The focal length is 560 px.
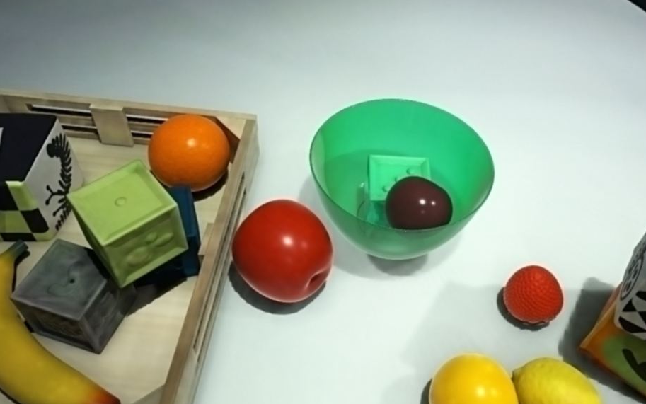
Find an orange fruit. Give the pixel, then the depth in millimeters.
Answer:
(194, 153), 481 millimeters

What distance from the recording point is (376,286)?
18.67 inches

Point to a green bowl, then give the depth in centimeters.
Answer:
[346,140], 51.3 centimeters

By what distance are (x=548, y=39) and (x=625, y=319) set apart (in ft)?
1.590

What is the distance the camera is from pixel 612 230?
1.710ft

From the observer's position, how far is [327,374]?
0.423 metres

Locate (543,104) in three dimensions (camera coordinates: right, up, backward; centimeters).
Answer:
(25.9, 11.4, -64.0)

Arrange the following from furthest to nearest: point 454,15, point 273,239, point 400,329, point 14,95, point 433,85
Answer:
1. point 454,15
2. point 433,85
3. point 14,95
4. point 400,329
5. point 273,239

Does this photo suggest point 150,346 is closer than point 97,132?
Yes

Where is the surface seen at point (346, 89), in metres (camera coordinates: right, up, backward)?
(0.028, 0.130, -0.645)

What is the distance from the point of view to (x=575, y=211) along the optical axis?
1.754 feet

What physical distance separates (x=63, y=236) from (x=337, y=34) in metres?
0.412

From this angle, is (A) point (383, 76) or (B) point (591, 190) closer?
(B) point (591, 190)

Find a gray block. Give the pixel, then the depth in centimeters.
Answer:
(85, 292), 40.1 centimeters

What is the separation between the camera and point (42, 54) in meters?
0.667

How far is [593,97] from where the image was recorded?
65.2 centimetres

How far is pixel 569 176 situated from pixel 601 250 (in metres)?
0.093

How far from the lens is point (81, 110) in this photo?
605 millimetres

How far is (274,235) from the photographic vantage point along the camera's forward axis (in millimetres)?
413

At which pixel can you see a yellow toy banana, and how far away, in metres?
(47,377), 0.378 metres

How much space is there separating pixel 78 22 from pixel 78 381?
1.634 ft
